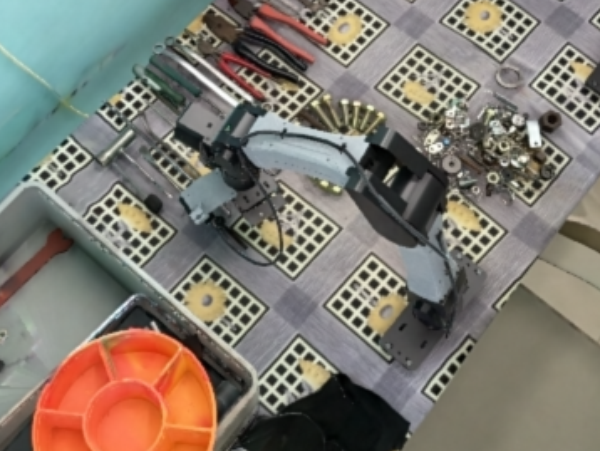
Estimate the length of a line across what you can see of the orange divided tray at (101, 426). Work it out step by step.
Physical size ≈ 23.8 cm
Edge pixels: (32, 426), (216, 426)
Size in the image = 216 - 32 = 184 px
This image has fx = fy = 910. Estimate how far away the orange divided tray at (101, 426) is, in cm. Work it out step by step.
Depth = focal length · physical size / size in the image = 910 · 23.8 / 184 = 117.7 cm
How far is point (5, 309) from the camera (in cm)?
139.2
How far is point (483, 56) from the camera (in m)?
1.597
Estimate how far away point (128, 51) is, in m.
1.711
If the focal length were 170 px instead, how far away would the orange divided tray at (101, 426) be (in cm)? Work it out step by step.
Depth = focal length · physical size / size in the image = 170 · 23.8 / 184 = 22.0 cm
